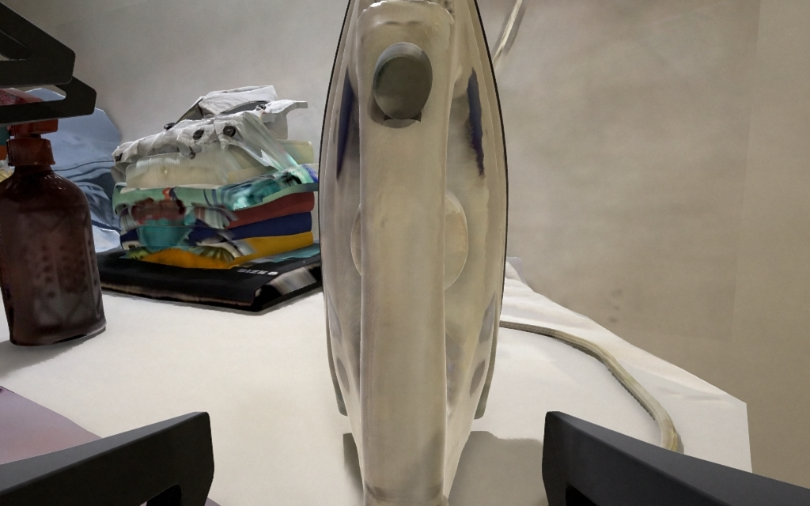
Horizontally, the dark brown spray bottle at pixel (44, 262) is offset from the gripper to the left.
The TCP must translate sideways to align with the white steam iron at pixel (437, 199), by 0.6 inches to the right.
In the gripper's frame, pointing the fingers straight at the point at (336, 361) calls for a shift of 1.1 inches to the left and 2.0 inches down.
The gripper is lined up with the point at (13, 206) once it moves 11.6 inches to the left and 0.0 inches up.
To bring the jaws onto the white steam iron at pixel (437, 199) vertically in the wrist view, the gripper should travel 1.6 inches up.
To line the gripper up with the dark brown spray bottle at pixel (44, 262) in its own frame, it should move 11.1 inches to the left and 1.8 inches down.
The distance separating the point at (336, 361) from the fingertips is 6.2 inches.
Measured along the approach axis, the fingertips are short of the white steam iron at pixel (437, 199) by 2.1 inches.
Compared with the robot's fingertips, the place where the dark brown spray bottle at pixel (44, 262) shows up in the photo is higher.
